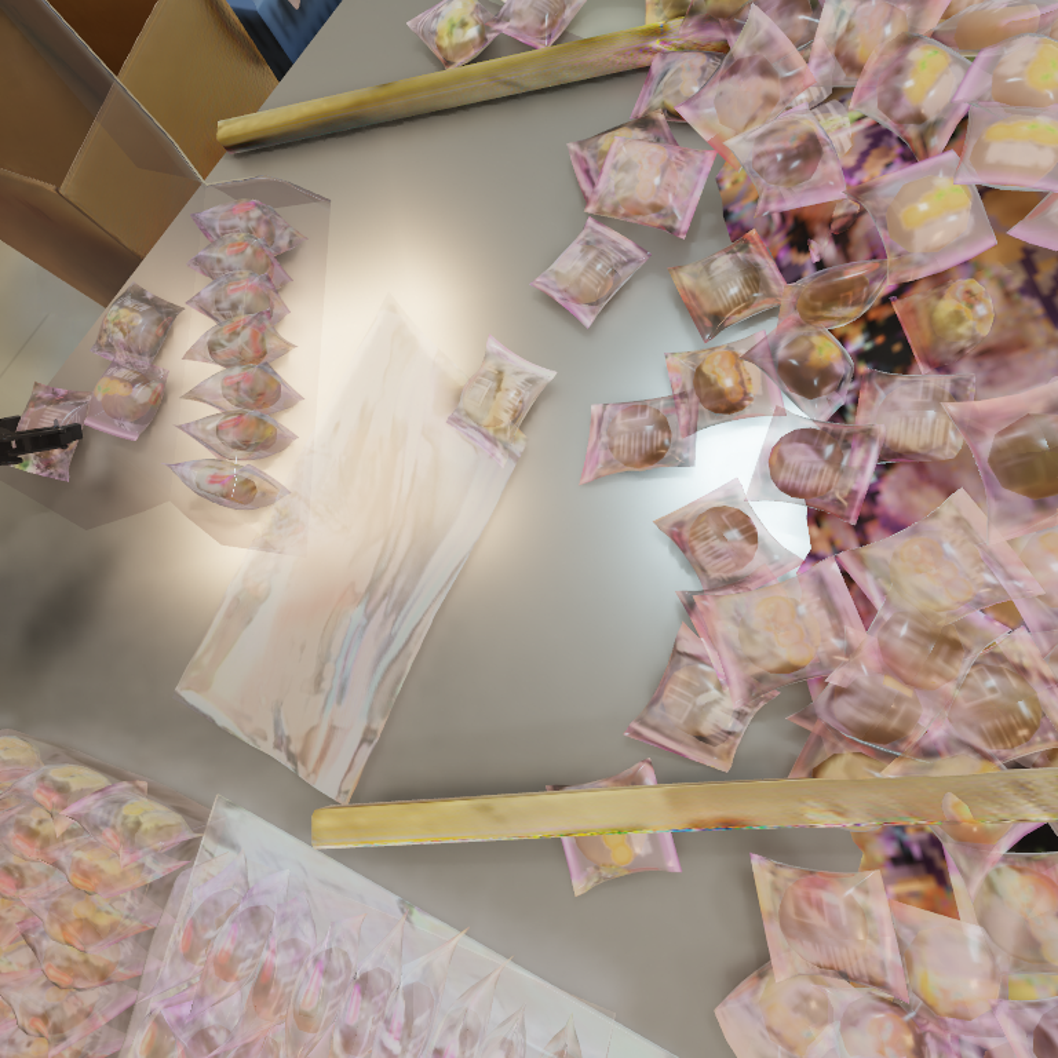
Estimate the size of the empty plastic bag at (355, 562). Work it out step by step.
Physical span ≈ 36.9 cm
Edges: (260, 749), (456, 365)
Span in the image = √((456 - 260)² + (749 - 365)²) = 431 px
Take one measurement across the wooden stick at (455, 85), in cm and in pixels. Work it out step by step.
Physical span ≈ 47.8 cm
Edges: (216, 137), (679, 38)
Span in the image = √((679 - 216)² + (137 - 38)²) = 473 px
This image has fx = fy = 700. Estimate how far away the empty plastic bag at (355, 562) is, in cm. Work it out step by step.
Depth = focal length · physical span / span in the image = 700 · 36.9 / 431 = 59.9 cm
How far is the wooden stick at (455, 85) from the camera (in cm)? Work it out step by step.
Depth = focal length · physical span / span in the image = 700 · 47.8 / 473 = 70.7 cm
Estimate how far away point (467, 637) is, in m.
0.583
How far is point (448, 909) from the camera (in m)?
0.538
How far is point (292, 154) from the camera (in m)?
0.743
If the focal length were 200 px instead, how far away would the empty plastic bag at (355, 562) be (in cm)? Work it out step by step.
Depth = focal length · physical span / span in the image = 200 · 36.9 / 431 = 17.1 cm
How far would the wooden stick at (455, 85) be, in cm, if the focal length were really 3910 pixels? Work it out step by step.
Depth = focal length · physical span / span in the image = 3910 · 47.8 / 473 = 395.1 cm
